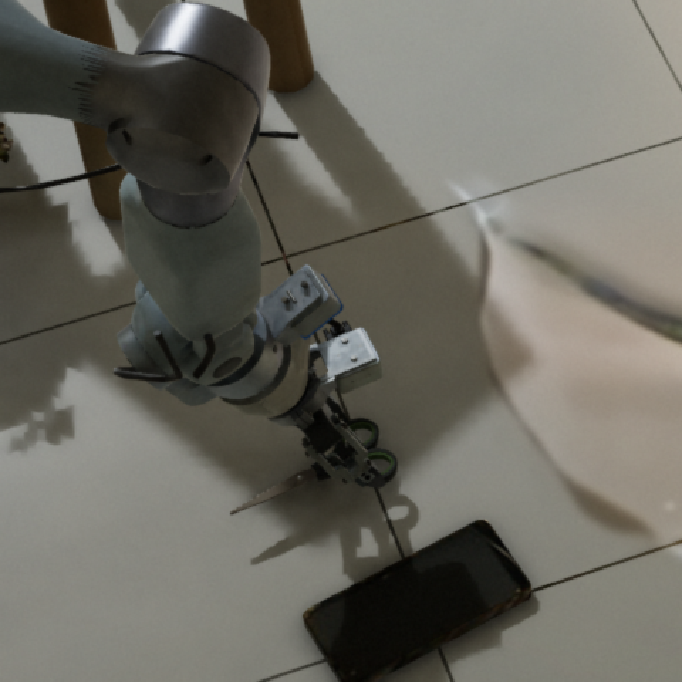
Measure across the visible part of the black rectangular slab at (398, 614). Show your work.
Physical size ≈ 18.6 cm
Opposite edges: (322, 655), (511, 554)
Apparent size = √((511 - 322)² + (655 - 554)²) = 214 px
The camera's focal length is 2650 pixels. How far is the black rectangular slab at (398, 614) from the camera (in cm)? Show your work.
Distance from the camera = focal length × physical size / apparent size = 2650 × 18.6 / 214 = 230.3 cm
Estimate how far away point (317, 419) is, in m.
2.228
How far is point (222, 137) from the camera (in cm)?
173.2
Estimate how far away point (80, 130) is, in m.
2.472
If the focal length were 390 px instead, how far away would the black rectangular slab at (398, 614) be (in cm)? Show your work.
Distance from the camera = focal length × physical size / apparent size = 390 × 18.6 / 214 = 33.9 cm
